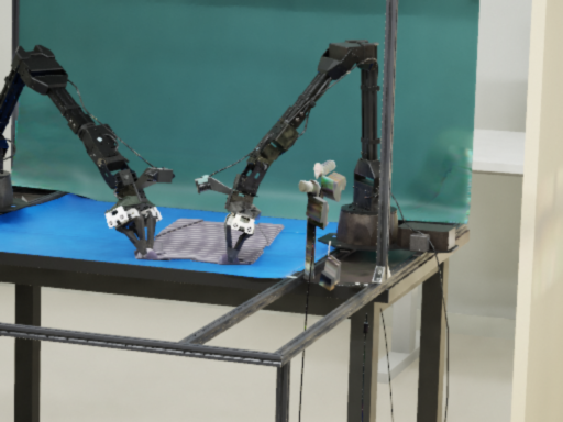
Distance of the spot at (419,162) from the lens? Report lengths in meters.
4.81 metres
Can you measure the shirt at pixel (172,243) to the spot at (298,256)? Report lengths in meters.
0.29 metres
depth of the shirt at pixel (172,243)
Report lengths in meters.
4.51 metres
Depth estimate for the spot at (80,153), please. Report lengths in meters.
5.08 metres
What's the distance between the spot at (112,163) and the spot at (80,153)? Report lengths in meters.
0.73 metres
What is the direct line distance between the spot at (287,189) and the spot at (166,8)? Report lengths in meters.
0.53 metres
